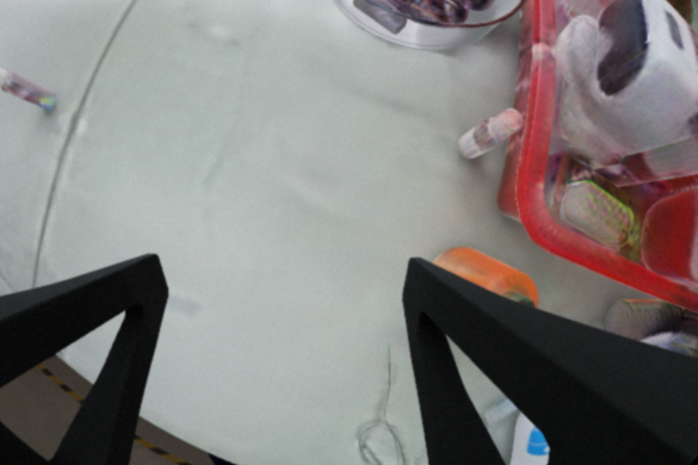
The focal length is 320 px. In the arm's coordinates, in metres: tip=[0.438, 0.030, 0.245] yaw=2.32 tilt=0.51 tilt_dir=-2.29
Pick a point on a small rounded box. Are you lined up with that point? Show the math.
Small rounded box: at (587, 216)
Going straight down, the gripper lands at: (316, 242)
Offset right in the picture ~ 0.171 m
Offset up in the picture ~ 0.014 m
Picture right, in the arm's axes = (cos(yaw), sin(yaw)) = (cos(2.32), sin(2.32)) = (-0.681, 0.732)
Picture up, in the arm's axes = (-sin(yaw), cos(yaw)) = (-0.732, -0.681)
Move = offset right * picture right + offset up * picture up = 0.171 * (-0.681, 0.732) + 0.014 * (-0.732, -0.681) = (-0.127, 0.116) m
Goal = tip + move = (0.438, 0.030) + (-0.127, 0.116) = (0.311, 0.146) m
Length of the move = sqrt((-0.127)**2 + 0.116**2) = 0.172 m
Lined up (within 0.02 m)? 0.172 >= 0.02, so no
